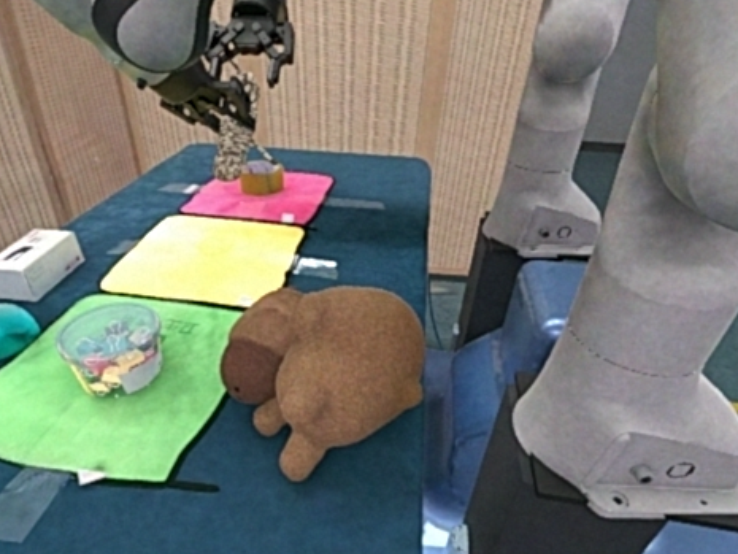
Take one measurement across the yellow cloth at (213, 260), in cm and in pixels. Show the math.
Actual span: about 41.4 cm
Endpoints: (108, 250), (337, 273)
Span in the image = sqrt((337 - 108)^2 + (273 - 250)^2) = 230 px
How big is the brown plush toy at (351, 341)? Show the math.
Actual span: about 18.8 cm
Endpoints: (258, 403), (408, 304)
Span in the image = sqrt((408 - 258)^2 + (403 - 304)^2) = 180 px
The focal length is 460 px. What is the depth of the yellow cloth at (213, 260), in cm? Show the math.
Distance from the camera = focal length * actual span / span in the image = 460 * 41.4 / 230 = 82.8 cm
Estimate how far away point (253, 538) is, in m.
0.401
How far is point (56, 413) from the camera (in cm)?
51.0
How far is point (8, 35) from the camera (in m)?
1.265
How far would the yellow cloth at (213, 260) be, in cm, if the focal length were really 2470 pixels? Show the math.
Distance from the camera = focal length * actual span / span in the image = 2470 * 41.4 / 230 = 444.6 cm
